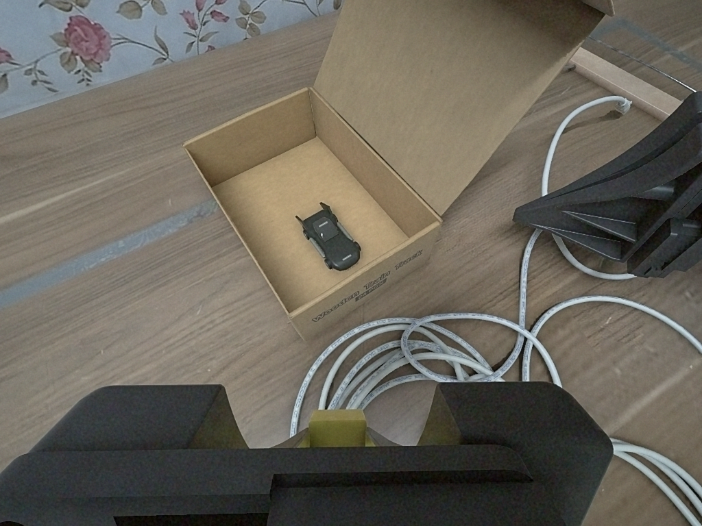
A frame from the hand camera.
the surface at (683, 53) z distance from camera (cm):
44.8
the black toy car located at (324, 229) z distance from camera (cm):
29.7
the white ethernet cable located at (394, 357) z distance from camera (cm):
25.0
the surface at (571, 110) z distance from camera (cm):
39.8
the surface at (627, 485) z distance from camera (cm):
22.6
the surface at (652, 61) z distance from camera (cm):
44.1
